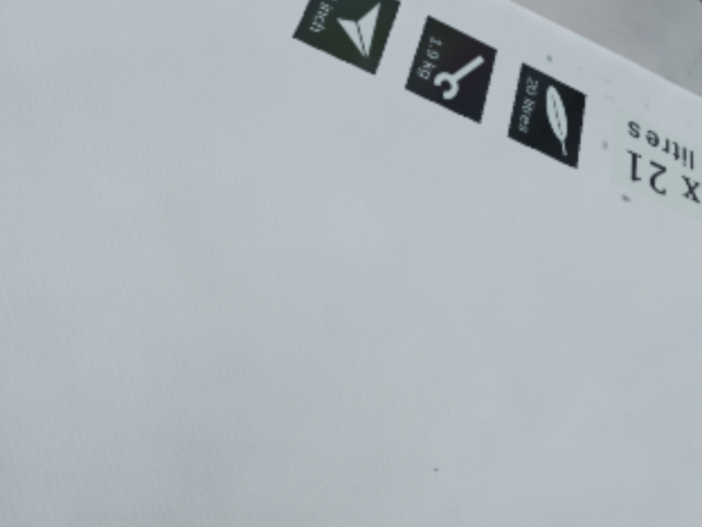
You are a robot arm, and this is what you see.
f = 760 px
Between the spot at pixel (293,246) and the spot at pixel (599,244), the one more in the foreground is the spot at pixel (293,246).
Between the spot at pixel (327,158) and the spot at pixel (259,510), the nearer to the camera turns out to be the spot at pixel (259,510).
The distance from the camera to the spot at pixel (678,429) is 16 cm.
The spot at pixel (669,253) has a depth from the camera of 18 cm.
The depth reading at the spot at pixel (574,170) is 19 cm.
